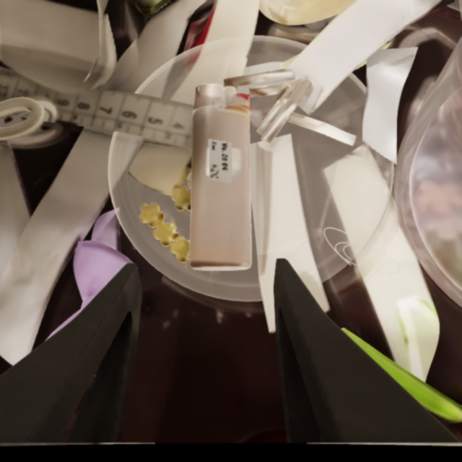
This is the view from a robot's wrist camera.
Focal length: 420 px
A grasp on the lighter seen at <214, 155> requires a jaw opening of about 0.023 m.
The gold flower charm seen at <162, 232> has a depth from the camera of 0.168 m.
The vector from the white ribbon seen at <380, 122> to the gold flower charm seen at <162, 232> has a length of 0.099 m.
